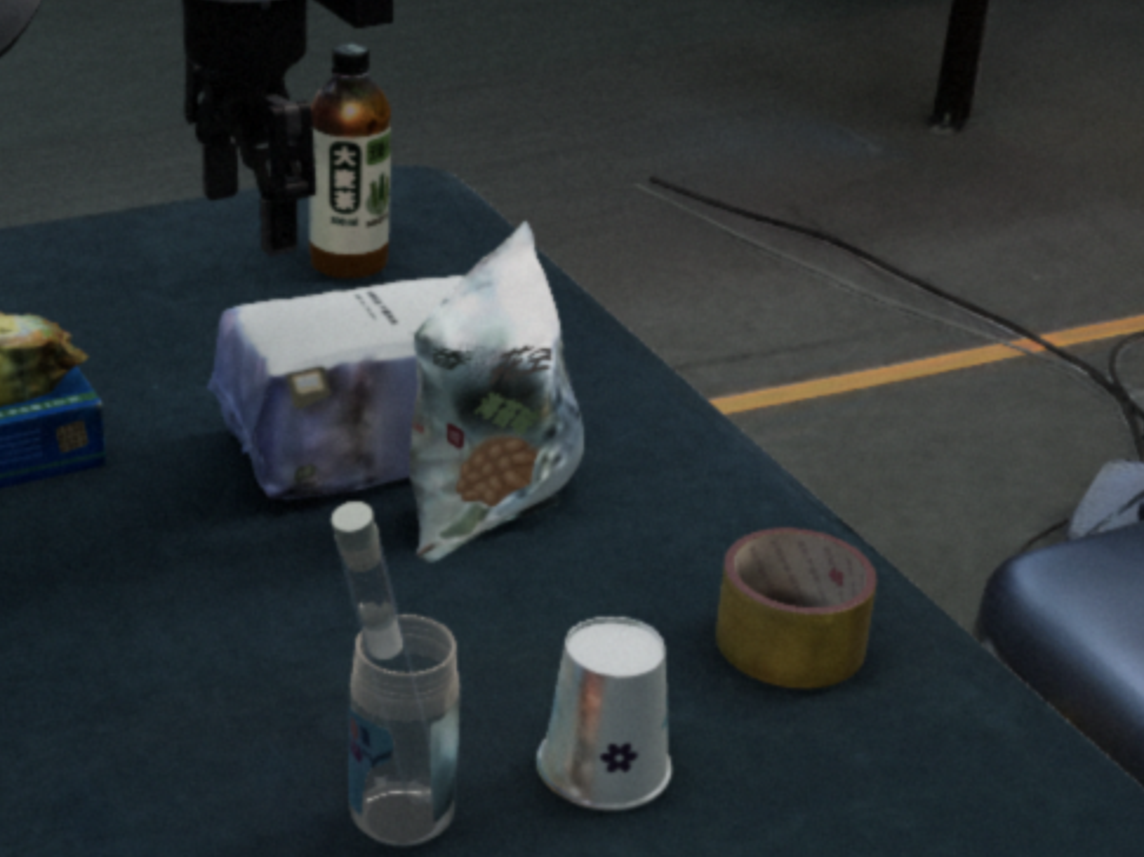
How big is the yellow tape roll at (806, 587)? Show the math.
Real span ≈ 8.8 cm
Edge pixels: (720, 597), (870, 619)
Span in the image = √((870 − 720)² + (619 − 597)²) = 152 px
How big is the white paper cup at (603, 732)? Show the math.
Real span ≈ 10.3 cm
Edge pixels: (603, 617), (603, 809)
Span in the image = 809 − 617 = 192 px
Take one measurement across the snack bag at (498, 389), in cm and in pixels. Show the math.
Real span ≈ 10.4 cm
Edge pixels: (416, 397), (569, 383)
Span in the image = √((569 − 416)² + (397 − 383)²) = 154 px
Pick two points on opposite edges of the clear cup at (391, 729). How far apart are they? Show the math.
Real span ≈ 5.7 cm
Edge pixels: (348, 729), (458, 729)
Span in the image = 458 − 348 = 110 px
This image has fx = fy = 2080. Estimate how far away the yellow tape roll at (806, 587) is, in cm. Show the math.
Depth = focal length × real span ÷ span in the image = 2080 × 8.8 ÷ 152 = 120.4 cm
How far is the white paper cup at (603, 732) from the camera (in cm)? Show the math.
Depth = focal length × real span ÷ span in the image = 2080 × 10.3 ÷ 192 = 111.6 cm
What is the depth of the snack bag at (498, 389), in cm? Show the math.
Depth = focal length × real span ÷ span in the image = 2080 × 10.4 ÷ 154 = 140.5 cm
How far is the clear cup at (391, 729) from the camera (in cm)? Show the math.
Depth = focal length × real span ÷ span in the image = 2080 × 5.7 ÷ 110 = 107.8 cm
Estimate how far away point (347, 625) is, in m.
1.276
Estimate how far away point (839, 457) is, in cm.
289.4
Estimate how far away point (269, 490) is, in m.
1.380
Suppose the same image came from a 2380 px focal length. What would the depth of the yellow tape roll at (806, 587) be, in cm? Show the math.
Depth = focal length × real span ÷ span in the image = 2380 × 8.8 ÷ 152 = 137.8 cm
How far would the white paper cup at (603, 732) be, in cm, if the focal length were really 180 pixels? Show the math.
Depth = focal length × real span ÷ span in the image = 180 × 10.3 ÷ 192 = 9.7 cm
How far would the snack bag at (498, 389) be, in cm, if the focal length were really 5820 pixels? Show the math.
Depth = focal length × real span ÷ span in the image = 5820 × 10.4 ÷ 154 = 393.0 cm
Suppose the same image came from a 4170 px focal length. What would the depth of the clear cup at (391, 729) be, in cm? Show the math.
Depth = focal length × real span ÷ span in the image = 4170 × 5.7 ÷ 110 = 216.1 cm
